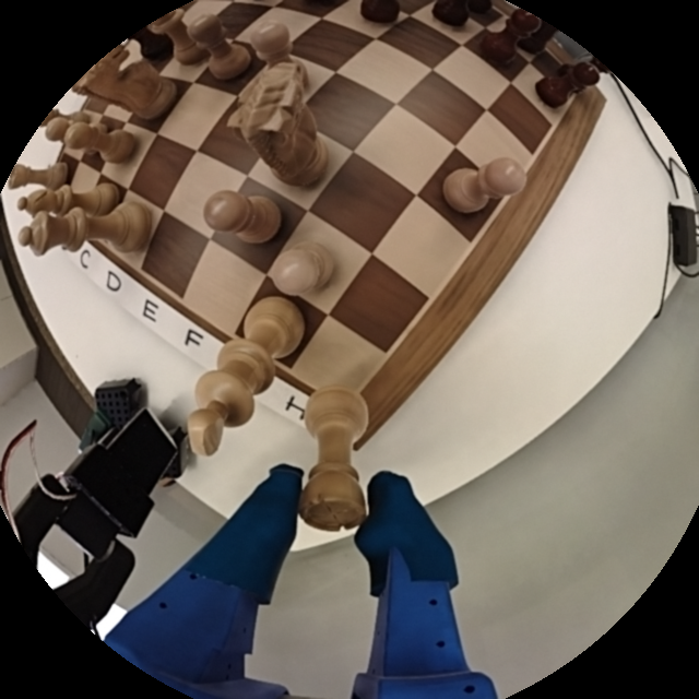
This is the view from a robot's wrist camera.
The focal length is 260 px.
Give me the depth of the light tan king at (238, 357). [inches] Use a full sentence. The range from the camera to the light tan king at (238, 357) is 3.3in.
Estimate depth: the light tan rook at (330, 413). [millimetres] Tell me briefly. The depth of the light tan rook at (330, 413) is 95mm.
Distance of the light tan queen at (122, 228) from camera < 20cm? Yes
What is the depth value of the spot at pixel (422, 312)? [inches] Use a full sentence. From where the picture was taken, the spot at pixel (422, 312) is about 5.6in away.
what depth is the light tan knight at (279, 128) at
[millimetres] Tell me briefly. The light tan knight at (279, 128) sits 50mm from the camera.
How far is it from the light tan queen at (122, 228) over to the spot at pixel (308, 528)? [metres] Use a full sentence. The actual distance between the light tan queen at (122, 228) and the spot at pixel (308, 528) is close to 0.309m.
